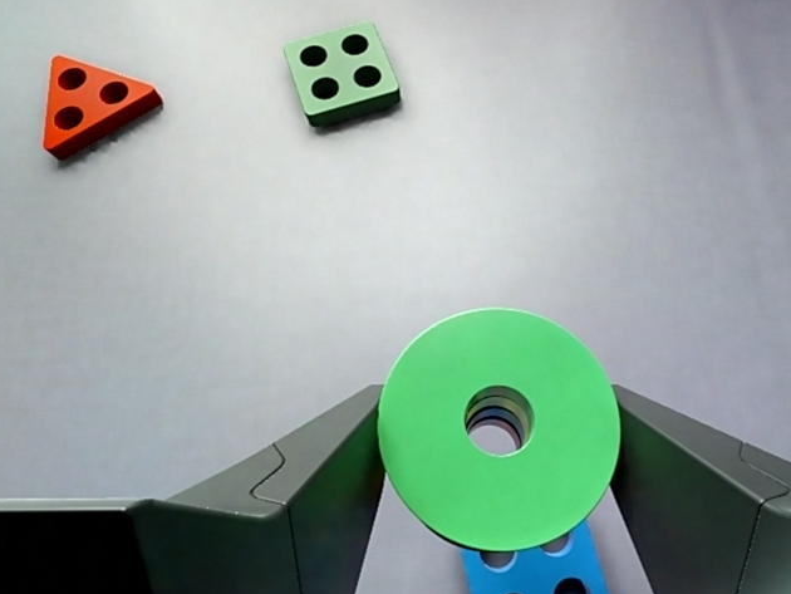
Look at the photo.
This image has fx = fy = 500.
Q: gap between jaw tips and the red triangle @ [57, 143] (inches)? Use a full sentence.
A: The Euclidean distance from the gripper fingertips to the red triangle @ [57, 143] is 9.2 in.
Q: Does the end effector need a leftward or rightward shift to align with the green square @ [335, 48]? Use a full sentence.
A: Relative to my fingers, the green square @ [335, 48] is on my left.
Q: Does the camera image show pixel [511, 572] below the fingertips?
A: Yes.
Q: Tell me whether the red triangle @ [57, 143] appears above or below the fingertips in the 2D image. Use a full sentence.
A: The red triangle @ [57, 143] appears above the fingertips in the 2D image.
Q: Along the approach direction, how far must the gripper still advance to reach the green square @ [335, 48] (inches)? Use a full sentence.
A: The axial distance from the jaws to the green square @ [335, 48] is 6.8 in.
